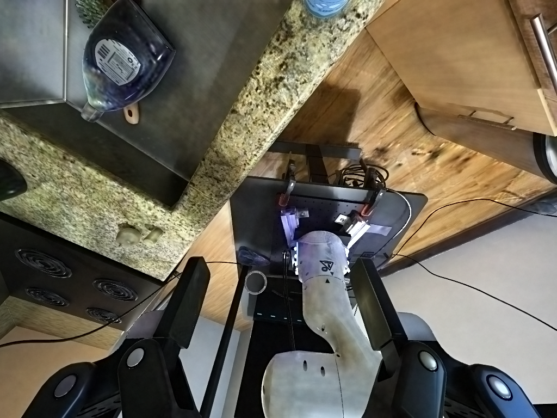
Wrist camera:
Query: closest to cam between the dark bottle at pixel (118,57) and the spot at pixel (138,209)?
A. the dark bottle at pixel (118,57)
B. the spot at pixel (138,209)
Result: A
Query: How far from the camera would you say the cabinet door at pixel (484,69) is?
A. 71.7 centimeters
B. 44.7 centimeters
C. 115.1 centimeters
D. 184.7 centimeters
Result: B
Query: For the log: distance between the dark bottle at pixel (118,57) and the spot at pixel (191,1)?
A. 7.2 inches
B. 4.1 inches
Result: A
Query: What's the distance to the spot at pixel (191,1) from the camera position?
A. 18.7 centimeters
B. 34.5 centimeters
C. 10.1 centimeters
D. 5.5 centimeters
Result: B
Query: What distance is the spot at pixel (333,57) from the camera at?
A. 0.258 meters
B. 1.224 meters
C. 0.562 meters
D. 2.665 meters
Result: A
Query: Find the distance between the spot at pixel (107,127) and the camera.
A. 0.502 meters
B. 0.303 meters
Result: A
